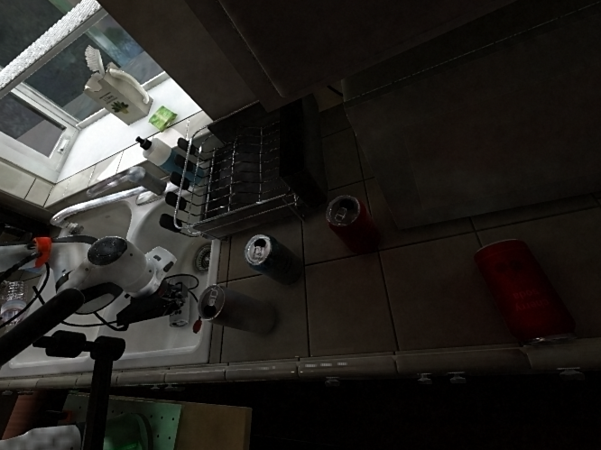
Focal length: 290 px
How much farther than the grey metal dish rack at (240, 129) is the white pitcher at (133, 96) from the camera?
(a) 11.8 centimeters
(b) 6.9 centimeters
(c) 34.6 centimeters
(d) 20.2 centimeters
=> d
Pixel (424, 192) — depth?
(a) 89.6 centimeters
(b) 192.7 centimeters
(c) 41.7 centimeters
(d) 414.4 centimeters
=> c
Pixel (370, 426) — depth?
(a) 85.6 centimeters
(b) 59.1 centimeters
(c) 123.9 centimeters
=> c
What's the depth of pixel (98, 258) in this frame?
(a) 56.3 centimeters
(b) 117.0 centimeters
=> a
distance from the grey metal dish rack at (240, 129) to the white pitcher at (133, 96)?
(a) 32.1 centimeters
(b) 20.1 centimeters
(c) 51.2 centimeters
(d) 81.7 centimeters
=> c
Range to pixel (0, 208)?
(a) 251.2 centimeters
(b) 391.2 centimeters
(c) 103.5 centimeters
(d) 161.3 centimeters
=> c
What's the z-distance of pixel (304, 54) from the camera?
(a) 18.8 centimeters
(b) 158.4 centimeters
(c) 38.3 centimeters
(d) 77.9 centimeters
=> a
